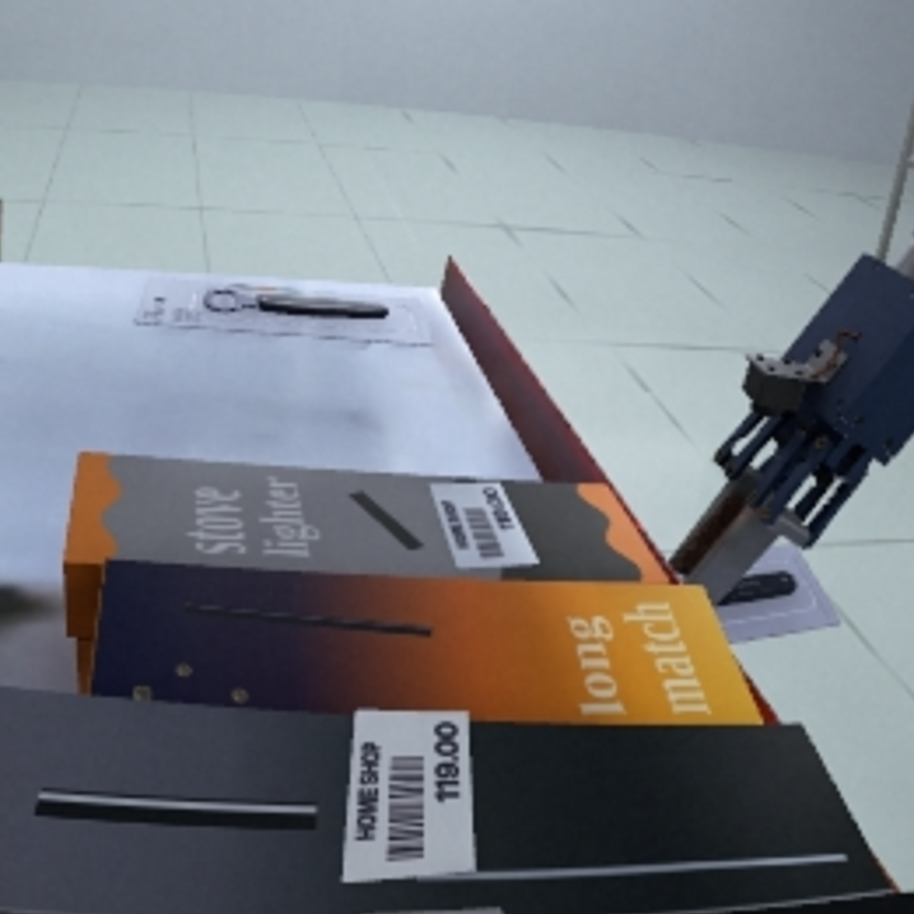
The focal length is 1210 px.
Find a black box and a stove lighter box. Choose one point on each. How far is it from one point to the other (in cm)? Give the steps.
Black box: pixel (208, 793), depth ~ 22.7 cm
Stove lighter box: pixel (393, 523), depth ~ 36.6 cm
Difference across the image ~ 4.2 cm
Depth difference = 36.6 - 22.7 = 13.9 cm
Straight-line distance = sqrt(difference across the image**2 + depth difference**2) = sqrt(4.2**2 + 13.9**2) = 14.5 cm
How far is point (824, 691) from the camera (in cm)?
201.3
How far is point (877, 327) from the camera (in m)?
0.581
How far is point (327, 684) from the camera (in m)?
0.285
